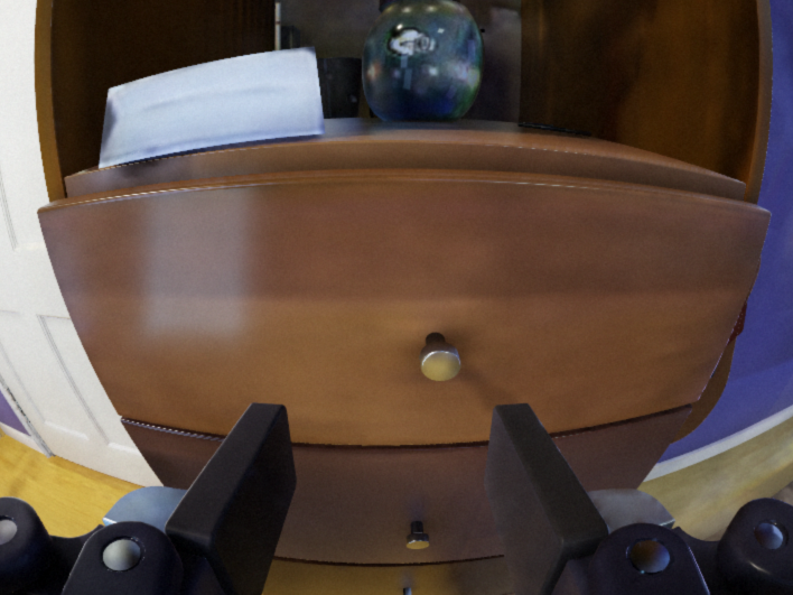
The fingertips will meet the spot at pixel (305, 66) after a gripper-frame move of three centimetres to the left, eleven centimetres up and eight centimetres forward.
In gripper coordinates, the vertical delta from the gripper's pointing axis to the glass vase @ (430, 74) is fifteen centimetres up.
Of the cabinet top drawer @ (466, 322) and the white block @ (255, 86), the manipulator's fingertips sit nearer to the cabinet top drawer.
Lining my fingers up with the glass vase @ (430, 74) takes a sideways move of three centimetres to the right.
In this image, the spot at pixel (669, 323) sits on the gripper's right.
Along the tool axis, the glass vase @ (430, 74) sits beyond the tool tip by seventeen centimetres.
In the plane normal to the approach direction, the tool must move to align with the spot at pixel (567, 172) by seven centimetres to the right and seven centimetres up.
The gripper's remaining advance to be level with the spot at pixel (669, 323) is six centimetres.
